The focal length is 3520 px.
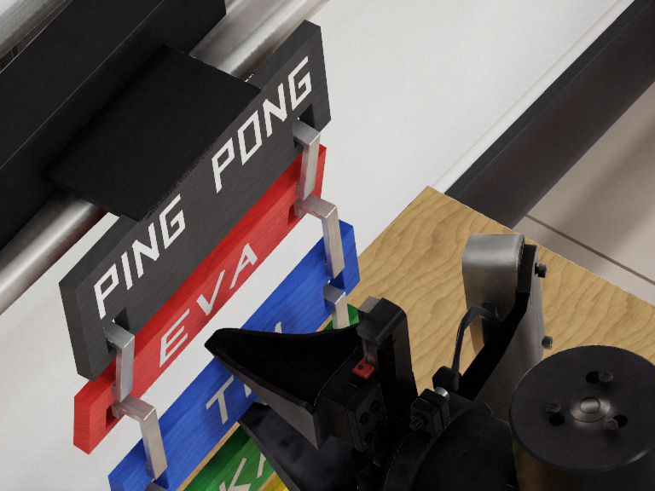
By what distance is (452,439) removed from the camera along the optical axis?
1384 mm

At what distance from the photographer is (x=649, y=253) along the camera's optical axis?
259.6cm

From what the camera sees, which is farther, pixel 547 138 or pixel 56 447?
pixel 547 138

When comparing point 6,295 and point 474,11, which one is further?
point 474,11

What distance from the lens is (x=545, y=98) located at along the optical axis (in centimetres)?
257.5

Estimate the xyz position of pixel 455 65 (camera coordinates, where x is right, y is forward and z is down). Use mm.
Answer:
(89, 2458, -126)

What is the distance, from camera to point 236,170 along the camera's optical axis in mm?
1381

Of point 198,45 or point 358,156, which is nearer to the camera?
point 198,45

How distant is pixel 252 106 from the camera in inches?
53.94

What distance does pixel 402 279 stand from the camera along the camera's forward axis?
177.5 centimetres

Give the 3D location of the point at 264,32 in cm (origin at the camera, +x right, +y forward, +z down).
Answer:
(-2.5, 140.0, -8.5)

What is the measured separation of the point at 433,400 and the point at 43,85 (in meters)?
0.195

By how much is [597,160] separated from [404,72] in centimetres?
30.4

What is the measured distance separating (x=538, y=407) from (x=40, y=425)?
949 millimetres

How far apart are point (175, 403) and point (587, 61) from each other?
3.984 feet

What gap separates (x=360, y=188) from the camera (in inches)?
95.63

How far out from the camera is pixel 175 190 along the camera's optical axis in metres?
1.345

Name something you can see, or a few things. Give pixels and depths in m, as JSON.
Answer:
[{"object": "blue slat", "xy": [170, 441], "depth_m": 1.420}, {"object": "black ping pong sign", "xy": [123, 124], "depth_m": 1.364}]
